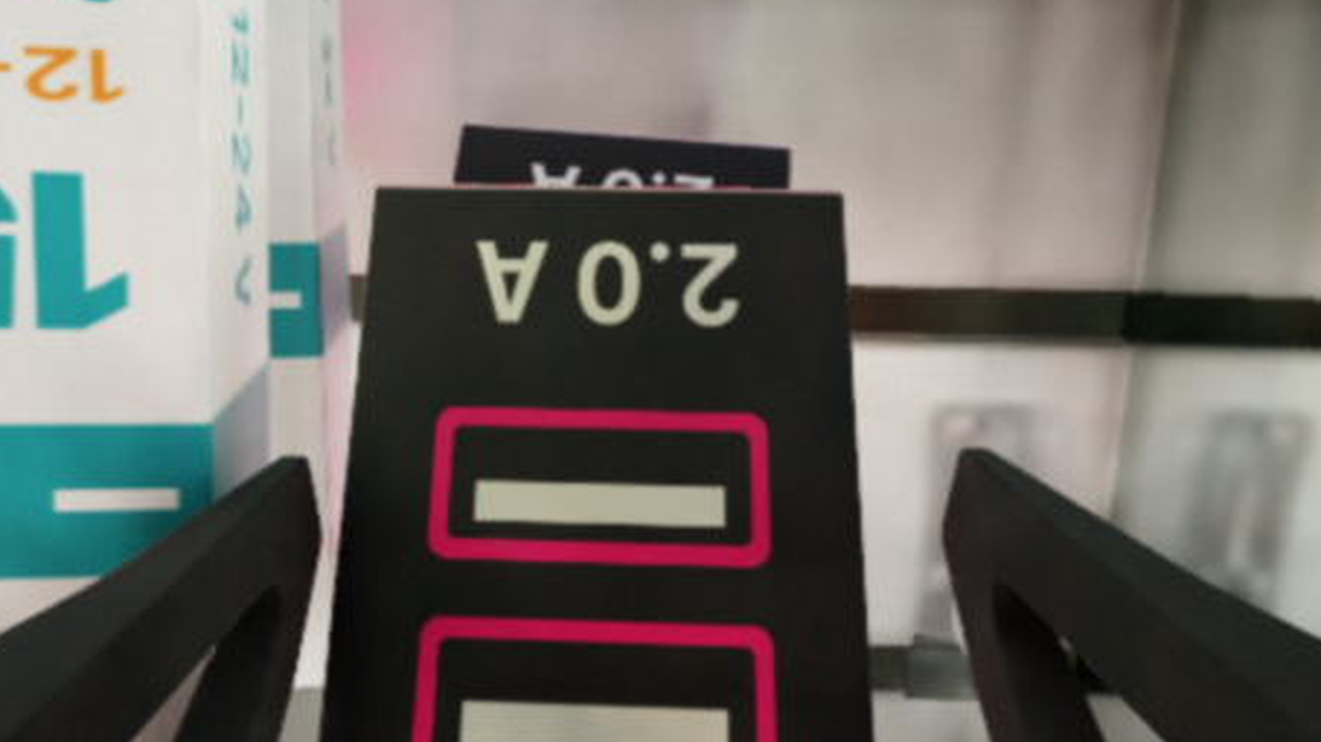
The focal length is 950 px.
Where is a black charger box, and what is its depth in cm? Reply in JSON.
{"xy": [519, 688], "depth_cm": 10.8}
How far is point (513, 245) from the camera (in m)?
0.125
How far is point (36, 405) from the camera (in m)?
0.096
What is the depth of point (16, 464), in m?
0.096
